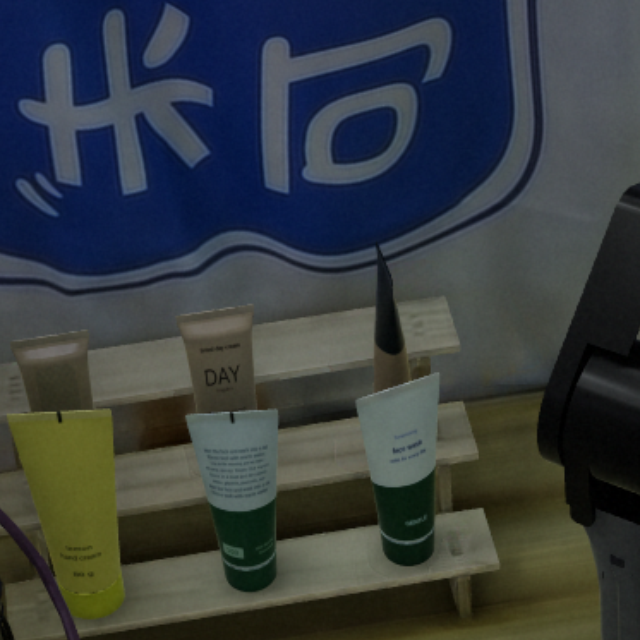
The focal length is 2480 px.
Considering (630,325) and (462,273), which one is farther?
(462,273)

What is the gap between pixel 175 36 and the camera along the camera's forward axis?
4.755ft

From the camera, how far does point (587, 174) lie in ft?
5.069

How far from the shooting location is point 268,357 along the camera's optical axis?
150.4 cm

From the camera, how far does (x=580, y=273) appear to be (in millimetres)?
1592

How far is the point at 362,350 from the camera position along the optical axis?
1.503m

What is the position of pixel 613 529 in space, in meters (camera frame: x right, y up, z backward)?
(0.127, -0.091, -1.070)

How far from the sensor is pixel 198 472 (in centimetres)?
148.8

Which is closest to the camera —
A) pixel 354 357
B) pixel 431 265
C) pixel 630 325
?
pixel 630 325

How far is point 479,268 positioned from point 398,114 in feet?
0.494

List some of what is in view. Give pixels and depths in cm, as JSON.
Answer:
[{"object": "beige cosmetic tube", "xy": [64, 369], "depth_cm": 141.5}, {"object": "foundation tube", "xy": [386, 362], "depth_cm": 144.5}, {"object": "tiered wooden shelf", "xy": [194, 596], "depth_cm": 146.3}, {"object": "yellow tube", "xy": [60, 455], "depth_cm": 138.5}, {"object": "beige cream tube", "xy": [230, 345], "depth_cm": 142.3}]

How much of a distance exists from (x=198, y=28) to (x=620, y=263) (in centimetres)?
46.4

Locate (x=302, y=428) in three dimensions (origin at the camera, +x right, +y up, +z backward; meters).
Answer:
(-0.010, -0.066, -1.512)

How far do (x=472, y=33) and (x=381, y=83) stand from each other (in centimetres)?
6.6

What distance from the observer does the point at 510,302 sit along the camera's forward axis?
1.615 metres

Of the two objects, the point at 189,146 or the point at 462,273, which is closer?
the point at 189,146

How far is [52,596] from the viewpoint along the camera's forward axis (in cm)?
131.5
